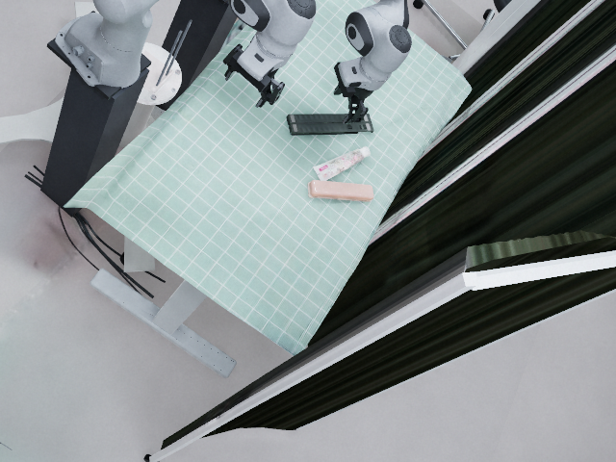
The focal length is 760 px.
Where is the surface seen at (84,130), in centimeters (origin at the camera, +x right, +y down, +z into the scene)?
(-63.0, -28.3, 214.7)

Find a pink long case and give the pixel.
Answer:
(344,193)

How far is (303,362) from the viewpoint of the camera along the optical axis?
140.5 cm

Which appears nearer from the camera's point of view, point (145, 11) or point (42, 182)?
point (145, 11)

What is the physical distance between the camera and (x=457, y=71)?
2.51 meters

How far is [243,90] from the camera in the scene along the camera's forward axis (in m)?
2.13

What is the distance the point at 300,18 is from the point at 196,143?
62.0cm

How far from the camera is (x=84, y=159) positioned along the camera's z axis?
2263mm

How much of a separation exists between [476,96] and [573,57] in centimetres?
96.9

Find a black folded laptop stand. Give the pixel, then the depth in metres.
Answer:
(321,125), 2.173 metres

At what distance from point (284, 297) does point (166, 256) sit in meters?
0.32

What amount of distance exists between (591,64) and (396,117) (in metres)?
0.77

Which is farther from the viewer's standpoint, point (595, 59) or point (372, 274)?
point (372, 274)

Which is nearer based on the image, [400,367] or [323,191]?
[400,367]

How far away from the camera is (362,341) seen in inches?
45.21

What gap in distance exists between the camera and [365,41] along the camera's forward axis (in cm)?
188.4

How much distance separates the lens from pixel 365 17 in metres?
1.88

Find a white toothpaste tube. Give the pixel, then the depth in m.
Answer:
(340,162), 2.145 m

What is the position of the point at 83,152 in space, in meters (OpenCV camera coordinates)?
(-0.659, -0.230, 2.238)

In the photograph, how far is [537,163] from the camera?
1.66 meters
